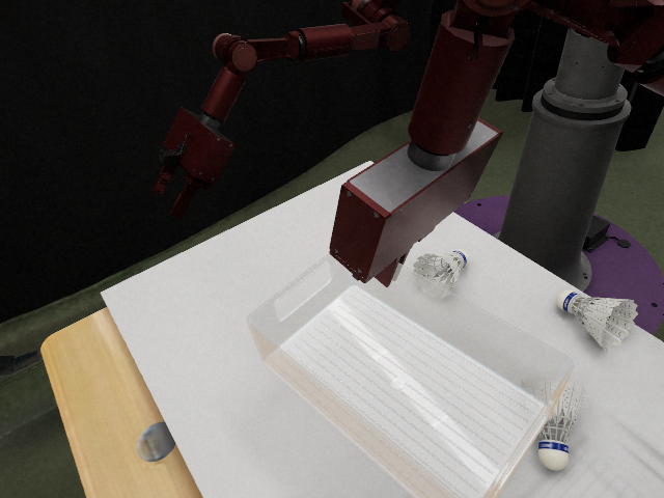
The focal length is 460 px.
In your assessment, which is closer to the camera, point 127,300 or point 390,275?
point 390,275

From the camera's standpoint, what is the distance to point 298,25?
164.6 centimetres

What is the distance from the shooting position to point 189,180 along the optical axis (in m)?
0.82

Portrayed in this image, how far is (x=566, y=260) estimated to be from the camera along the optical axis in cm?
99.5

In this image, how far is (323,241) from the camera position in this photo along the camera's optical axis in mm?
702

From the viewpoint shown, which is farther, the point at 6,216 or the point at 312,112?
the point at 312,112

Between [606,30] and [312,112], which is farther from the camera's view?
[312,112]

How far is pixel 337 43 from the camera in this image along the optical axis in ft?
3.00

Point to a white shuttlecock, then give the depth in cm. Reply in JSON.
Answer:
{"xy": [459, 257], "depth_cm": 61.8}

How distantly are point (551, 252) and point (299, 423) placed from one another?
71.4 centimetres

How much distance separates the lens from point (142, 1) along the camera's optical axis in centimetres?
126.8

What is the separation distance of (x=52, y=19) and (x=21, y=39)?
9.0 centimetres

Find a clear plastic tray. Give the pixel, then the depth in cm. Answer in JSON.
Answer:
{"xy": [476, 406], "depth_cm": 42.8}

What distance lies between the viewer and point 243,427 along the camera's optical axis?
1.622 ft

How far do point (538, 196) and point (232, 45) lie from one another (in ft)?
2.10

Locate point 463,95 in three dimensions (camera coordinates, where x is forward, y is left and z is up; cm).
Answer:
(30.2, -8.6, 10.0)

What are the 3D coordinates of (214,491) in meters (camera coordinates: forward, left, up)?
(0.450, 0.114, -0.235)

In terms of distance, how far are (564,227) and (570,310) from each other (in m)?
0.43

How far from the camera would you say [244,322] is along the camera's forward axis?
0.60 m
